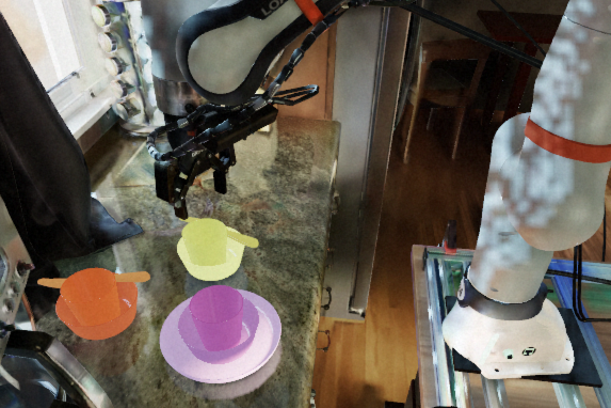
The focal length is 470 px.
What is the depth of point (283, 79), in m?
0.457
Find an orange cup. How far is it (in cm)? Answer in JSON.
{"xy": [98, 302], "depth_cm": 68.5}
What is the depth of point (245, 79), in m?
0.507
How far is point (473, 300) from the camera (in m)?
0.759
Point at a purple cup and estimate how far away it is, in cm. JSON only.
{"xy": [212, 308], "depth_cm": 72.6}
